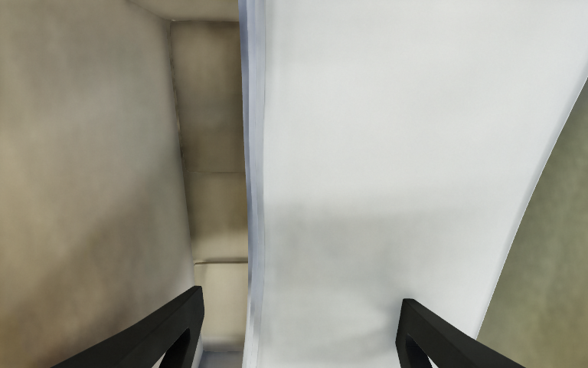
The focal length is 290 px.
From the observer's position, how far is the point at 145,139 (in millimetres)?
113

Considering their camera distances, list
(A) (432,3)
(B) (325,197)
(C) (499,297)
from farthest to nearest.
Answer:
(C) (499,297)
(B) (325,197)
(A) (432,3)

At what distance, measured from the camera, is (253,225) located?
101mm

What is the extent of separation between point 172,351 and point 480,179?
0.360 feet

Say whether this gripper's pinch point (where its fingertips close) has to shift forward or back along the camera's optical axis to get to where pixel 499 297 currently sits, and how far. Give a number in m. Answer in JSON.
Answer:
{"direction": "forward", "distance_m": 0.018}

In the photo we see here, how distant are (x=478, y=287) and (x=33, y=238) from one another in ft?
0.415

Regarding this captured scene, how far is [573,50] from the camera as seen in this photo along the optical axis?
0.069 metres

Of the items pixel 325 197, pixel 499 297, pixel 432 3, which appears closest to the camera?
pixel 432 3

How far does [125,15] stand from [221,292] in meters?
0.152

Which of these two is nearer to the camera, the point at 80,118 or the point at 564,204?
the point at 80,118

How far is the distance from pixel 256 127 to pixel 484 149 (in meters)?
0.063

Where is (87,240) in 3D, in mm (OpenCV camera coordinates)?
(-57, 16, 79)

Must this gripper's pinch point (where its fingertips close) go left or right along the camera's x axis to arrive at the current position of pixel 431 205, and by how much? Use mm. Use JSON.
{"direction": "right", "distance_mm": 40}

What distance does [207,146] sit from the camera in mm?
149

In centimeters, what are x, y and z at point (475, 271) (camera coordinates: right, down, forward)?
(6.0, 2.9, 9.6)

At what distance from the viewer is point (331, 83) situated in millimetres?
69

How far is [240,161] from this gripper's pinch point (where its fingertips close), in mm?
77

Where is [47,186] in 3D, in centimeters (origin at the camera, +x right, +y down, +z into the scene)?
(-5.6, 0.1, 6.5)

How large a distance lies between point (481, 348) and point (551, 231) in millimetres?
64

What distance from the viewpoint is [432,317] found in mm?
85

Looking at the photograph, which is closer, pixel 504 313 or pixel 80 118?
pixel 80 118

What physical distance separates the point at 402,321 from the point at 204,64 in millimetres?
137

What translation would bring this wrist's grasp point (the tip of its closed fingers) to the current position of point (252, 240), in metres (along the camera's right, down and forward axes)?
(-0.019, -0.022, 0.009)

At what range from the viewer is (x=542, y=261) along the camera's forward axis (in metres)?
0.108

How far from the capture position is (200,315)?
107 millimetres

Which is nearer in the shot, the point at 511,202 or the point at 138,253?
the point at 511,202

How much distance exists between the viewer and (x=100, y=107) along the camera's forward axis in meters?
0.084
